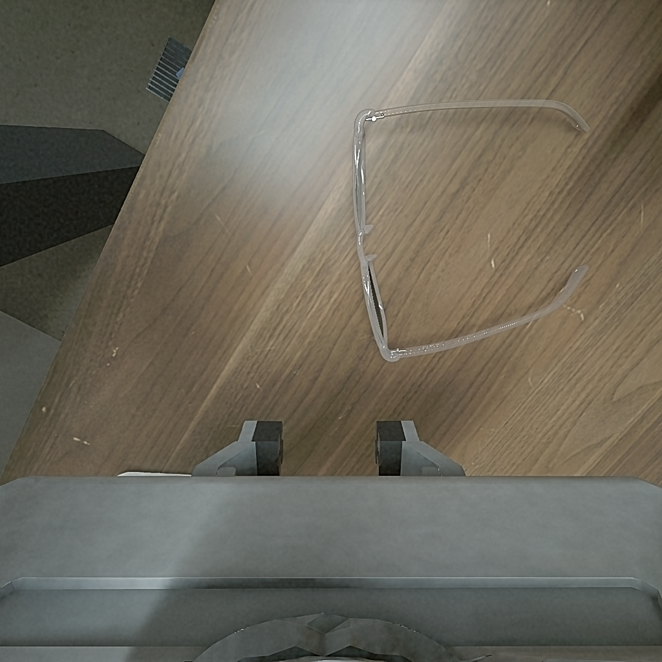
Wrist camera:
Which one is farther, camera-wise: the glasses located at (359, 188) or point (529, 176)? Answer in a sentence.
Answer:
Looking at the glasses located at (359, 188) and point (529, 176), the one further back is point (529, 176).
Which one is farther, camera-wise: point (76, 645) or point (71, 225)? Answer in a sentence.
Answer:
Looking at point (76, 645) and point (71, 225), the one further back is point (71, 225).
Which one is farther, camera-wise: point (345, 316) or point (491, 125)? Answer in a sentence.
Answer:
Looking at point (345, 316) and point (491, 125), the one further back is point (345, 316).
